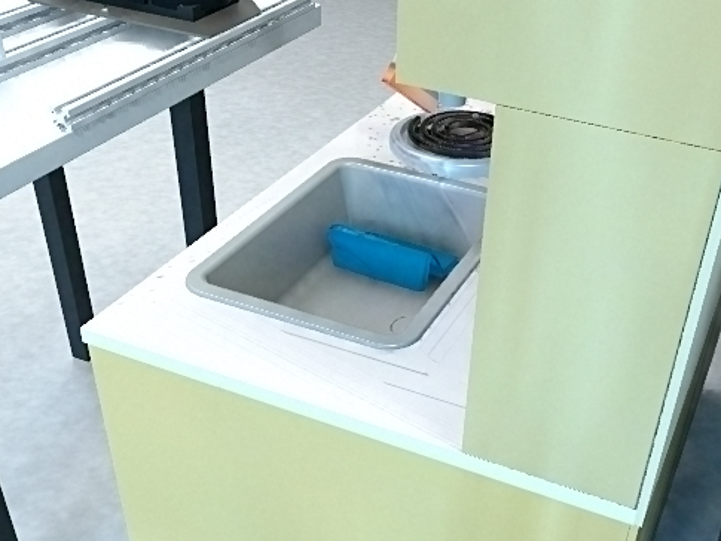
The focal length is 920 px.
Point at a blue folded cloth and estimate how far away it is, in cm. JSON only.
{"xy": [372, 250], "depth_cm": 80.3}
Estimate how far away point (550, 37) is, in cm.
39.0
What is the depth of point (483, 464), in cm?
54.4
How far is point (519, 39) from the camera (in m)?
0.396
